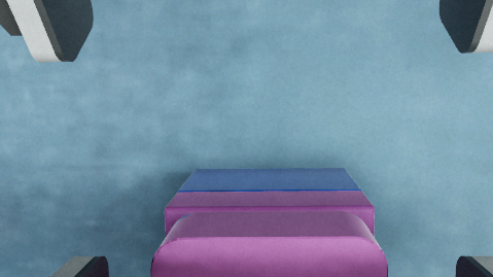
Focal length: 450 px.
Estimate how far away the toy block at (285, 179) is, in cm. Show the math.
Real span ~ 6.2 cm
Edges: (186, 180), (353, 179)
Span in pixels = sqrt((353 - 186)**2 + (180 - 179)**2) = 167 px
Distance from the camera = focal length * real span / span in pixels = 450 * 6.2 / 167 = 16.7 cm
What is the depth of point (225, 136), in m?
0.185
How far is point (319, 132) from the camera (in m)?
0.185
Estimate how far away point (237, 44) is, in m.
0.180
